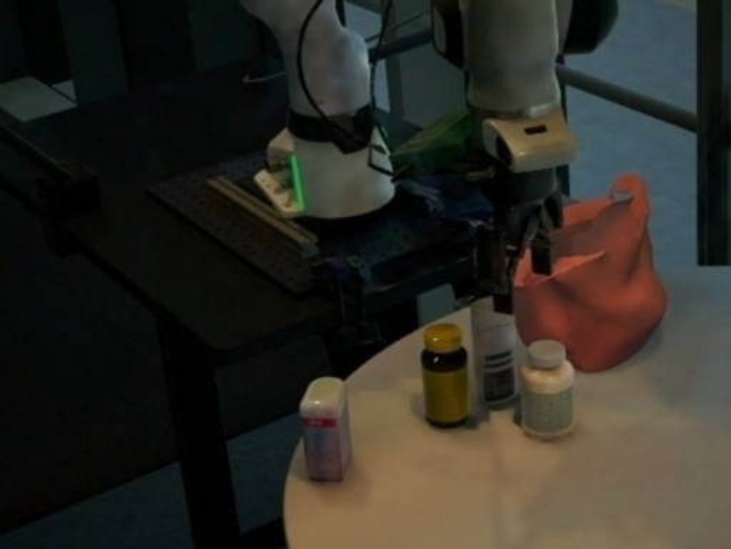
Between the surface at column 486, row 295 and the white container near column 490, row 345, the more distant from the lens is the surface at column 486, row 295.
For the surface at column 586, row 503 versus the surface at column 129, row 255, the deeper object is the surface at column 129, row 255.
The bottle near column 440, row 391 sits 166 cm from the camera.
